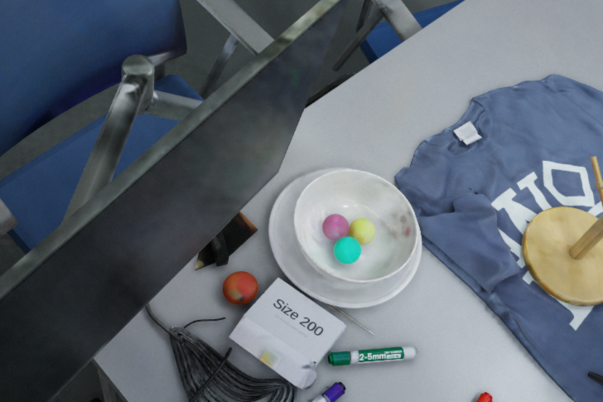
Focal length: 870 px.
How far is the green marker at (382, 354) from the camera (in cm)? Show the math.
True span ≈ 9.8 cm
Edges: (349, 357), (418, 352)
Span in pixels = √((418 − 349)² + (357 − 352)²) = 69 px
Depth = focal length × true span ÷ span in pixels = 870 × 9.8 ÷ 69 = 123.6 cm
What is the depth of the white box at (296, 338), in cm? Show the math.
True span ≈ 11.9 cm
Edges: (251, 306), (323, 357)
Span in pixels = √((323 − 251)² + (357 − 306)²) = 88 px
Depth = focal length × true span ÷ span in pixels = 870 × 11.9 ÷ 88 = 117.6 cm
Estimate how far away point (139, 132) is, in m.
1.679
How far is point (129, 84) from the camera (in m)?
1.039
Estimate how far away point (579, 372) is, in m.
1.246
